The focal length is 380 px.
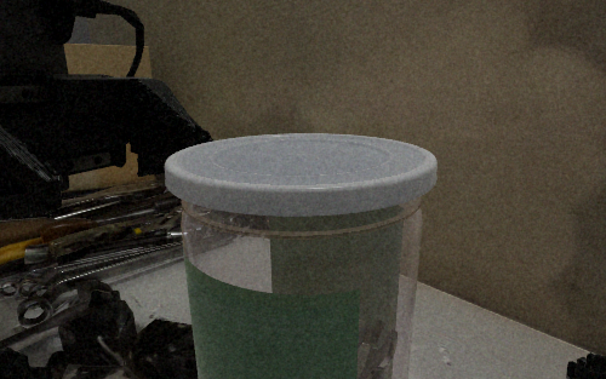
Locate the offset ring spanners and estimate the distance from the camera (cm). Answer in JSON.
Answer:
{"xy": [112, 273], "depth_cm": 39.8}

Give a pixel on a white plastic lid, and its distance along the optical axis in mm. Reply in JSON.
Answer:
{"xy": [361, 165], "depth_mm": 114}

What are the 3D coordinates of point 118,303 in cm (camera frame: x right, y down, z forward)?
(-14.5, 9.0, 29.6)

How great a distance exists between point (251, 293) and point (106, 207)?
524 millimetres

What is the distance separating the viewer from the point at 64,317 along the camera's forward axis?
0.325 meters

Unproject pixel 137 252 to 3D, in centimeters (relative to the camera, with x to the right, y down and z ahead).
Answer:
(-19.1, 7.3, 43.6)

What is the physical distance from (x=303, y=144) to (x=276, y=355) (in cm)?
7.9

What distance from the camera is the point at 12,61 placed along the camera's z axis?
0.217 m

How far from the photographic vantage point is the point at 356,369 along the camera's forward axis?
108 mm

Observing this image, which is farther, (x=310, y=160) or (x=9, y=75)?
(x=9, y=75)

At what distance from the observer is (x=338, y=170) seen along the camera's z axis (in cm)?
10.8

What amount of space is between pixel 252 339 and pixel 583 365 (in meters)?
0.075

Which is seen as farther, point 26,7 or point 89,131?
point 89,131

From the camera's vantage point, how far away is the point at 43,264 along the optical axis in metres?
0.409

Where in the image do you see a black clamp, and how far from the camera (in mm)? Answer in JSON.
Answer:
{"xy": [172, 355], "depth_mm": 267}

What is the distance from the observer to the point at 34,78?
0.221m

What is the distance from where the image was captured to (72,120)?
0.766 ft

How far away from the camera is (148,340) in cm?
28.5

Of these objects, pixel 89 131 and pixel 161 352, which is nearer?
pixel 89 131

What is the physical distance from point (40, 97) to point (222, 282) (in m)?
0.192
